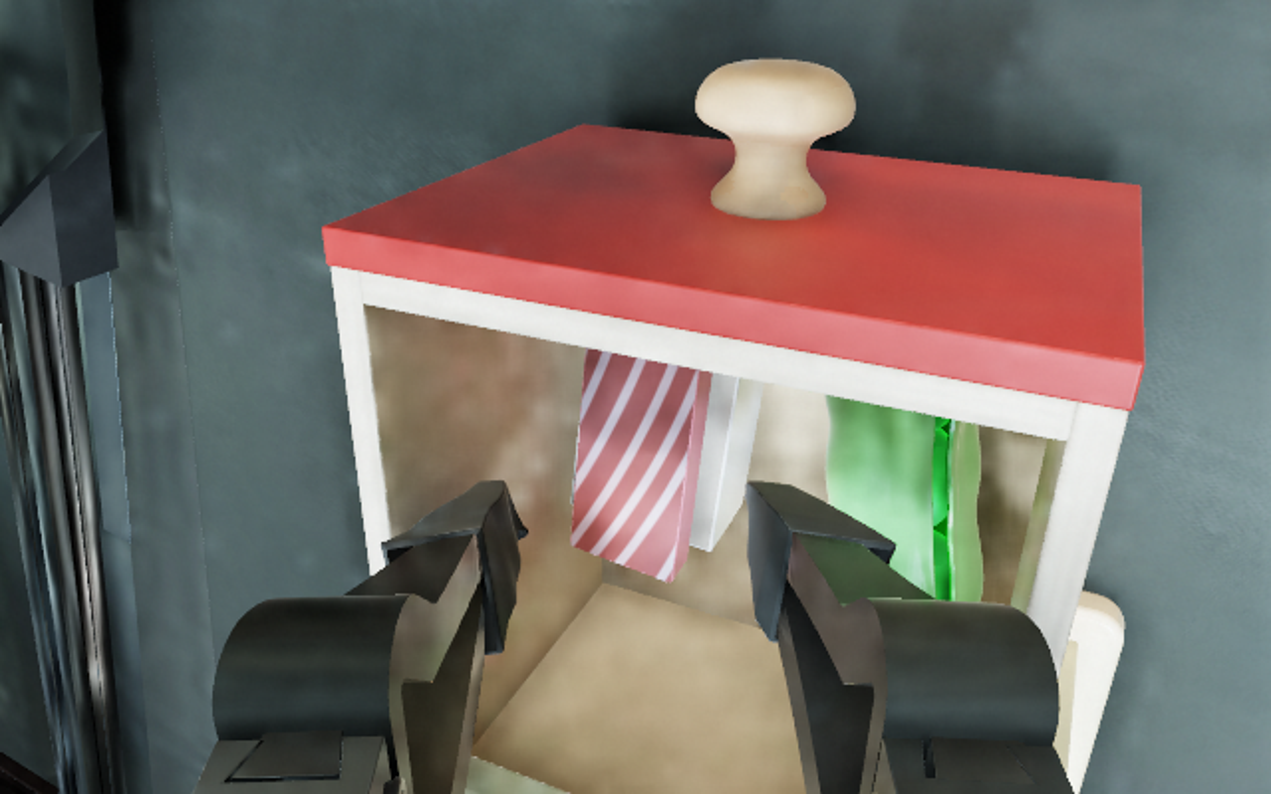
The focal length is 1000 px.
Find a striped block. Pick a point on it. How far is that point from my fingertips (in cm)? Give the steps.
Where the fingertips would meet: at (636, 506), depth ≈ 19.2 cm
Striped block: at (658, 471), depth ≈ 20.8 cm
Forward = object depth - fingertip depth = 20.8 - 19.2 = 1.6 cm
Right of the fingertips ≈ 0.5 cm
Down from the fingertips ≈ -0.6 cm
Straight-line distance = √(forward² + right² + down²) = √(1.6² + 0.5² + (-0.6)²) = 1.8 cm
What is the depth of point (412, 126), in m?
0.255
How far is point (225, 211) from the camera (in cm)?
29.4
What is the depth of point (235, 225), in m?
0.295
